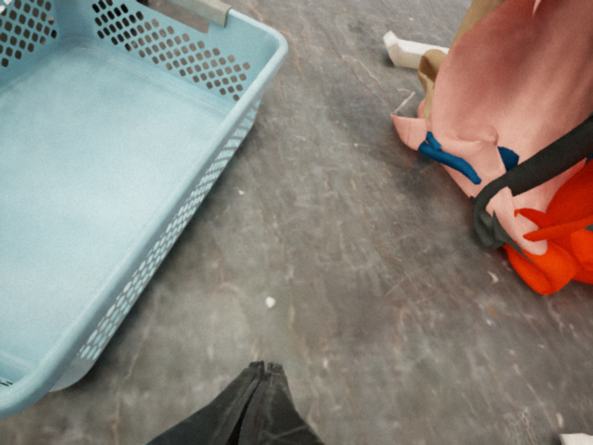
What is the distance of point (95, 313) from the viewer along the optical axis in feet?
0.458

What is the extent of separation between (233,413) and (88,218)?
0.749 feet

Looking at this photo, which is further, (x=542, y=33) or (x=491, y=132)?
(x=491, y=132)

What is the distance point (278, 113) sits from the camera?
14.47 inches

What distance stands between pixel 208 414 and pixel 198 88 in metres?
0.330

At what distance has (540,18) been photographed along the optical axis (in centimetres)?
24.1

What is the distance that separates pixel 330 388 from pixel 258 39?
0.277 meters

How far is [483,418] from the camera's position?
0.245m

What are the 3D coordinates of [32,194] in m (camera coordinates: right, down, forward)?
(-0.187, -0.020, 0.247)

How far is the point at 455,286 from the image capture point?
0.301 metres

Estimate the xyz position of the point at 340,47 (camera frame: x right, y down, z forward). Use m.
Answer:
(0.060, -0.236, 0.470)

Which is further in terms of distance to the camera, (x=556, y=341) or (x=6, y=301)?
(x=556, y=341)

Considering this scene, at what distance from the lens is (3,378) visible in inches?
7.05

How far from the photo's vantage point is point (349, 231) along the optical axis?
30.6cm

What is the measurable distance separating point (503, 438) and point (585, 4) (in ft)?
0.989

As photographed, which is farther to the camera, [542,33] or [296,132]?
[296,132]

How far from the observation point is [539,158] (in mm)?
265

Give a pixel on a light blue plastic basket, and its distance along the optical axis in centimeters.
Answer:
(82, 234), 24.2 centimeters
